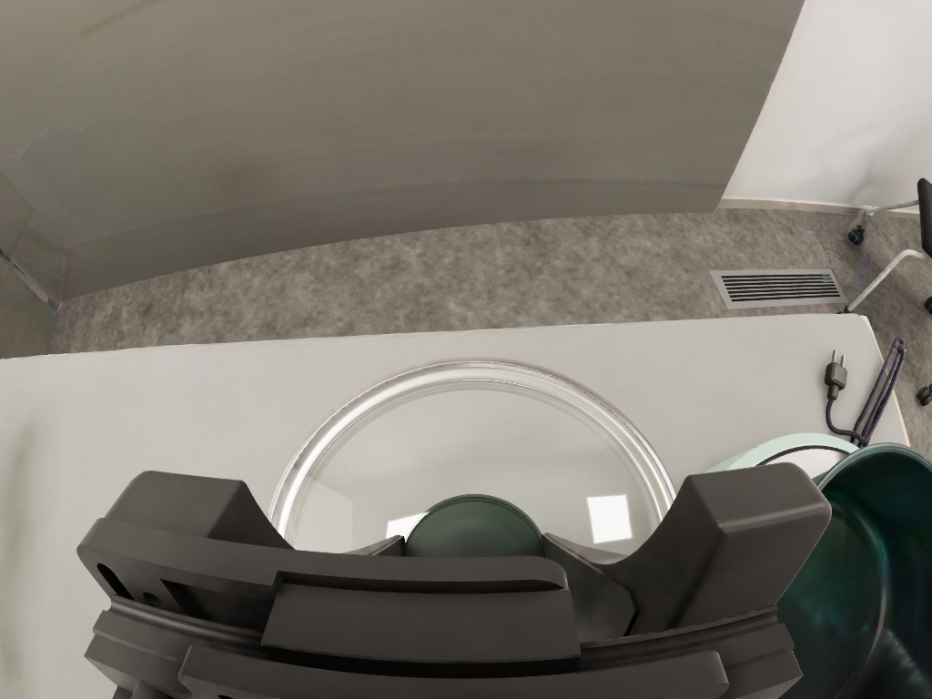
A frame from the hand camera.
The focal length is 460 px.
- How far must the jaws travel forward to reach the level of the black power cord at pixel (840,373) (mm)? Leave out the unit.
= 193
- Must the jaws be moved left so they line up with the black power cord at pixel (840,373)?
= No
